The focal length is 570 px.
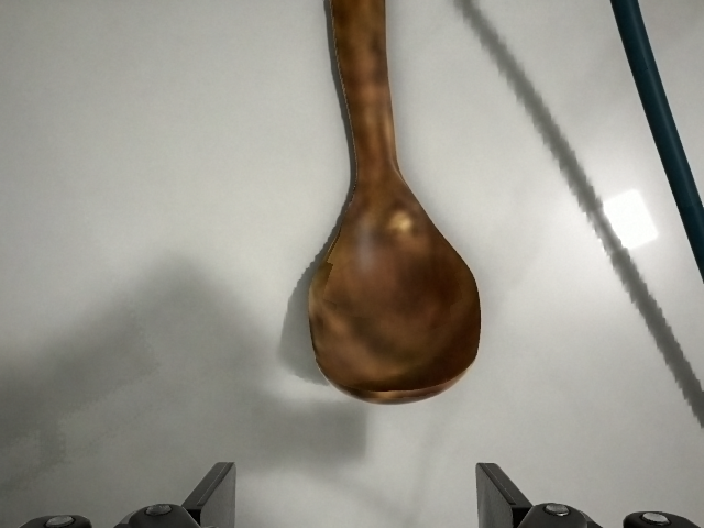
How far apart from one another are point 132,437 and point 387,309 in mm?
154

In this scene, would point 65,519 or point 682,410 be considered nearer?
point 65,519

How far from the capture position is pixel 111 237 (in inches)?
11.91

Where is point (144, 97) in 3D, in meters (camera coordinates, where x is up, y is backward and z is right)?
(0.088, -0.300, -0.110)

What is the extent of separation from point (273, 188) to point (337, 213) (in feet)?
0.118

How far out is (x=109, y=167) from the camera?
30.2 cm

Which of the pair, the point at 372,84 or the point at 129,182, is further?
the point at 129,182

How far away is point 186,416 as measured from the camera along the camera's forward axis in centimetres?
30.0

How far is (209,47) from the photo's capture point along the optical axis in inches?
11.65

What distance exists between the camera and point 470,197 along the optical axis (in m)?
0.284

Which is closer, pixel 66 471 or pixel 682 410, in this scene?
pixel 682 410

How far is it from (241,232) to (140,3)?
0.436 feet

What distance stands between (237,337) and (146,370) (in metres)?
0.053

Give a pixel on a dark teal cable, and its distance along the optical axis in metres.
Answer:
(672,153), 0.219 metres

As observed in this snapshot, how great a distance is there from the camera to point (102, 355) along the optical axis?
0.997ft

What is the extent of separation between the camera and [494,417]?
0.933ft

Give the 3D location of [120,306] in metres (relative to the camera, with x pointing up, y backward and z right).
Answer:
(-0.023, -0.303, -0.124)

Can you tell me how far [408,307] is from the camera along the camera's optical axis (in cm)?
27.6

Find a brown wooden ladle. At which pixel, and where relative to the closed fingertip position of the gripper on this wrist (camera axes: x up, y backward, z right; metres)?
(383, 272), offset (0.064, -0.112, 0.015)
